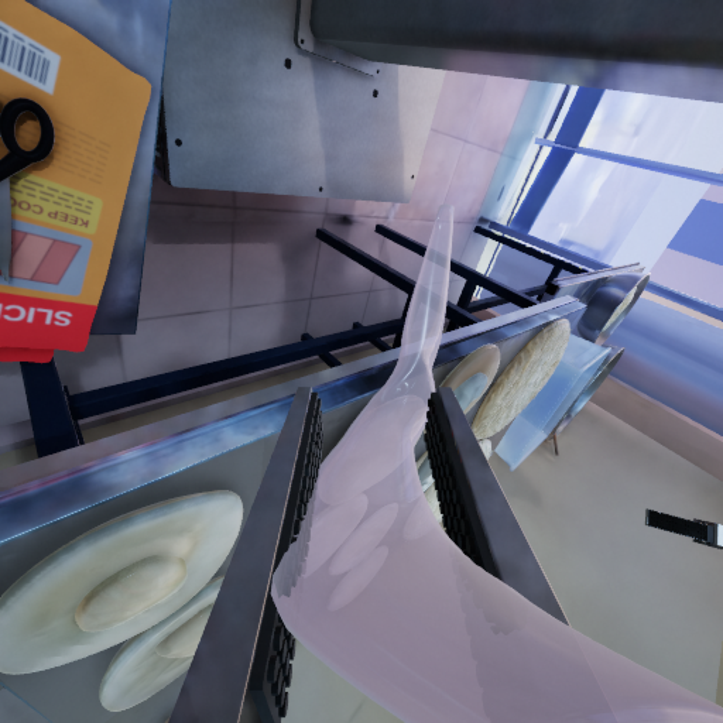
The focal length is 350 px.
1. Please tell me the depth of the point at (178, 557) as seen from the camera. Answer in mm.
259 millimetres
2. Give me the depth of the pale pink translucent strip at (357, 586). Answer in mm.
48 millimetres
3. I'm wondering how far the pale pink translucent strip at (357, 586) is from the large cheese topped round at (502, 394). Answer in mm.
597 millimetres
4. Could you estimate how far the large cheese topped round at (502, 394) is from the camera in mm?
594 millimetres
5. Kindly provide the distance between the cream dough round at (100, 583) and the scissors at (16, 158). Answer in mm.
288 millimetres
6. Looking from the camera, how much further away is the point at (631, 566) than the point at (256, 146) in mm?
385 millimetres
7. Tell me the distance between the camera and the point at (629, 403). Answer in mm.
1538 millimetres
